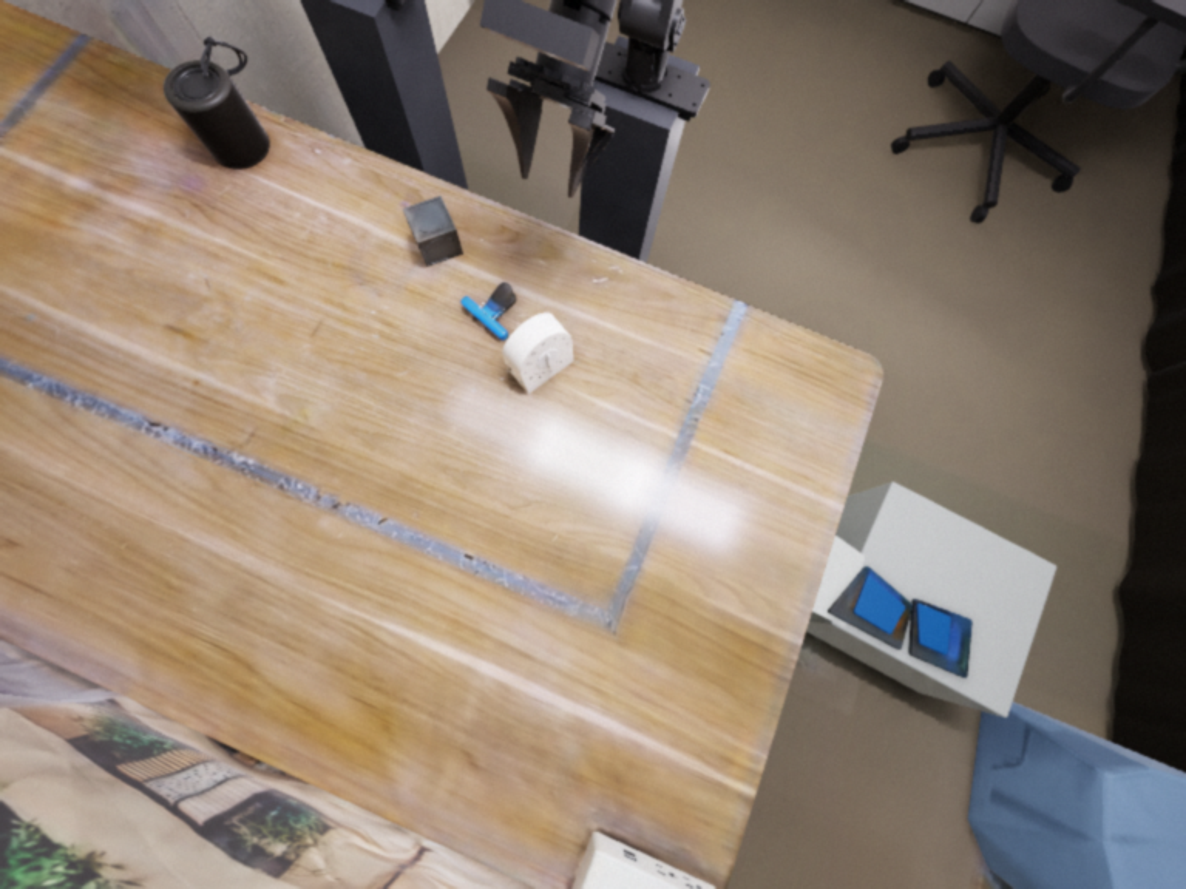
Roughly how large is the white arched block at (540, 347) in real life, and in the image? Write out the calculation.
Physical size ≈ 9.0 cm
Edges: (509, 371), (565, 329)
Apparent size = √((565 − 509)² + (371 − 329)²) = 70 px
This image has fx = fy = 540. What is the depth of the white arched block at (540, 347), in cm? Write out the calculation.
Distance = focal length × physical size / apparent size = 540 × 9.0 / 70 = 69.4 cm
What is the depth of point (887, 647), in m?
1.197
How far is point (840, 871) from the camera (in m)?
1.341
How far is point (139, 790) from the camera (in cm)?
42.2
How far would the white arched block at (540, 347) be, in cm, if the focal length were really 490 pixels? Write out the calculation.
Distance = focal length × physical size / apparent size = 490 × 9.0 / 70 = 63.0 cm
